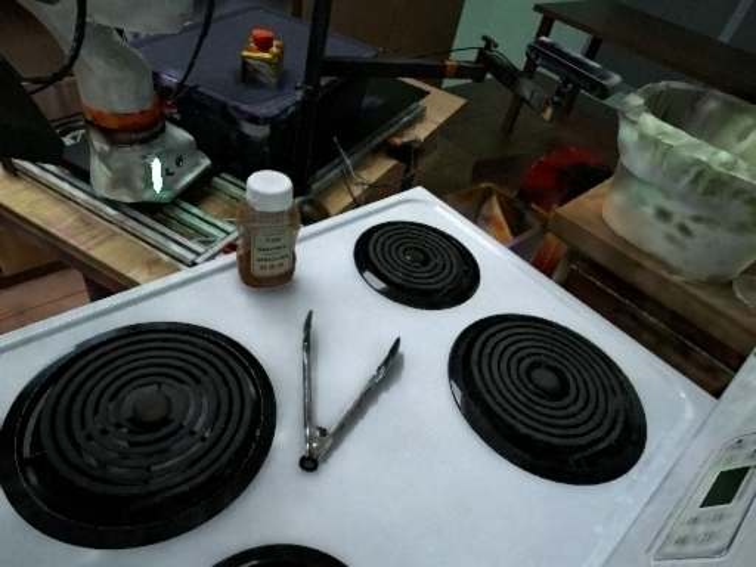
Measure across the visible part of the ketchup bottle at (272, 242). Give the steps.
True size ≈ 6.7 cm
Endpoints: (239, 242), (294, 242)
Size in the image = 294 - 239 = 55 px
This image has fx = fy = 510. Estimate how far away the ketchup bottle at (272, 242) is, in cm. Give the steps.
Depth = focal length * true size / size in the image = 510 * 6.7 / 55 = 62.1 cm
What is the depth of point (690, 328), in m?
0.893
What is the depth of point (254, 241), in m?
0.608
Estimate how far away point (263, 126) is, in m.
0.935
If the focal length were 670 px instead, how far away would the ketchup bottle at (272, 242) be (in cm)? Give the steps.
Depth = focal length * true size / size in the image = 670 * 6.7 / 55 = 81.6 cm
